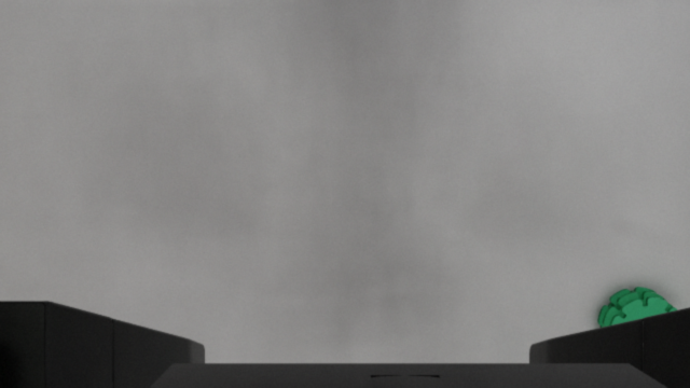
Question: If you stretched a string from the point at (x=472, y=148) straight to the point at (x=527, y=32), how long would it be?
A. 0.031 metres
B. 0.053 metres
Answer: B.

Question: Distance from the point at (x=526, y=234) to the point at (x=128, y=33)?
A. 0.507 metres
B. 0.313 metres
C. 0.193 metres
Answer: C.

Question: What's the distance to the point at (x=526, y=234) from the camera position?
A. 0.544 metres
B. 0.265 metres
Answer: B.

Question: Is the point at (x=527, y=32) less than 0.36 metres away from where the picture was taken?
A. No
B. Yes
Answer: B.

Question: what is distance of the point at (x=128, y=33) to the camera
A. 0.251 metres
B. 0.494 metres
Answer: A.

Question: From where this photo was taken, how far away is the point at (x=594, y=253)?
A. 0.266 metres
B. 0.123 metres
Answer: A.

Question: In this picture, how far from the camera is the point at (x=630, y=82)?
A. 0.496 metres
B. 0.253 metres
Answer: B.

